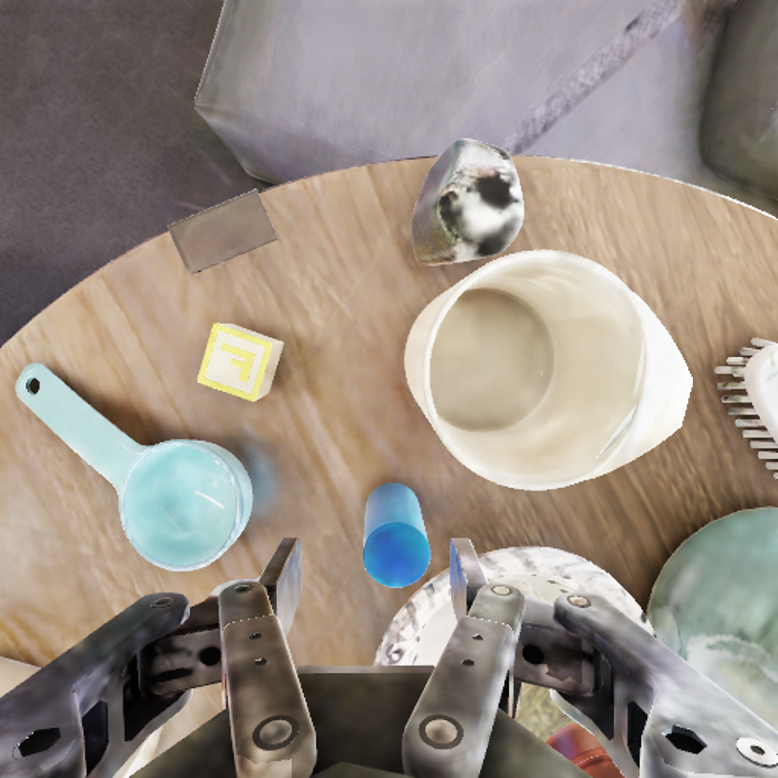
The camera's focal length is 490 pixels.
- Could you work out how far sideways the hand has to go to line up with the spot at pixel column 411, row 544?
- right by 14 mm
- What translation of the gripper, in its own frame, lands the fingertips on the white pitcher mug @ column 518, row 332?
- right by 72 mm, up by 87 mm and forward by 83 mm
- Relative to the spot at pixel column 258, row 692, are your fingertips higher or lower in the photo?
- higher
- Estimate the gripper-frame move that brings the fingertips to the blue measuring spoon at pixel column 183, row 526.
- left by 104 mm, down by 15 mm and forward by 79 mm
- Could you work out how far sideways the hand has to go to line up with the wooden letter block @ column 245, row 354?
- left by 62 mm
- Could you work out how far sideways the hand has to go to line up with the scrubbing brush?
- right by 190 mm
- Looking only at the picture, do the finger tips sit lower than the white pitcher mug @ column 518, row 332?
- yes
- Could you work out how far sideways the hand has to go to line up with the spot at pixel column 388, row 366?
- right by 4 mm
